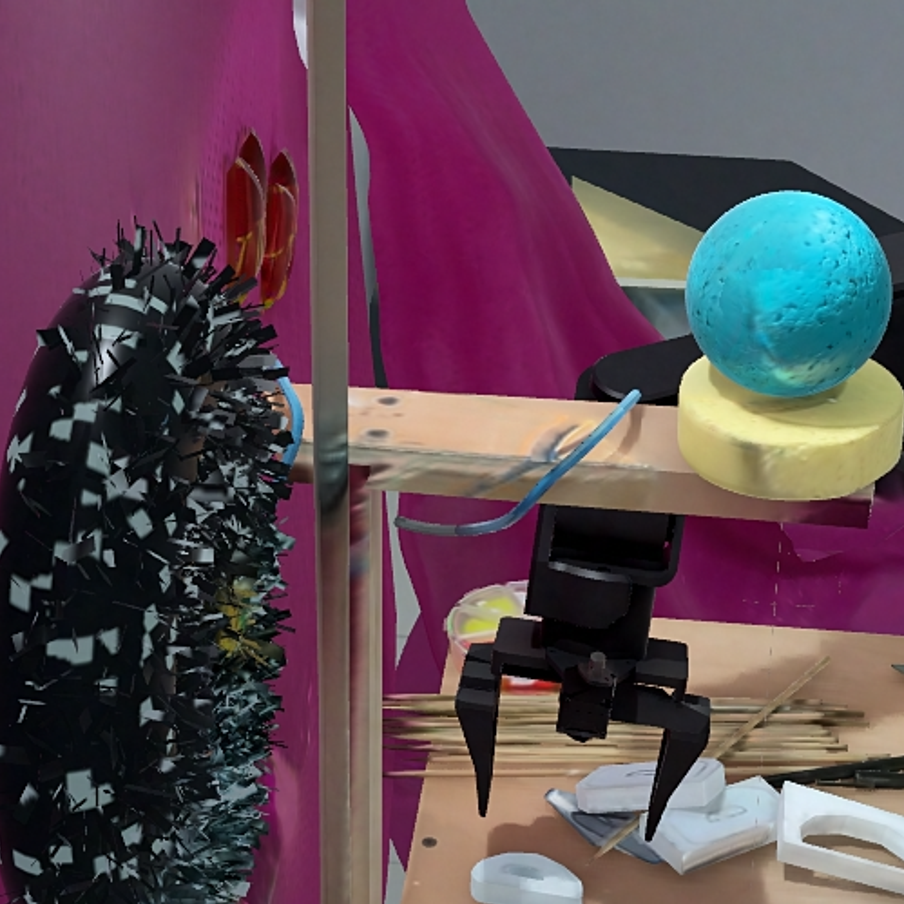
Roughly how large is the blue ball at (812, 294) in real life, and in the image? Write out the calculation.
Real size ~ 8.8 cm
Edges: (684, 294), (890, 294)
Size in the image = 890 - 684 = 206 px
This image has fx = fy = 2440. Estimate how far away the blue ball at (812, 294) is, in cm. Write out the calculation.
Depth = focal length * real size / size in the image = 2440 * 8.8 / 206 = 104.2 cm
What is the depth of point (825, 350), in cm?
103.1
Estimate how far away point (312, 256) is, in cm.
100.1
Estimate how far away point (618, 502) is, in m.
1.07
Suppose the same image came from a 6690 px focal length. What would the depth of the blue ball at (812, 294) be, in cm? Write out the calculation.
Depth = focal length * real size / size in the image = 6690 * 8.8 / 206 = 285.8 cm
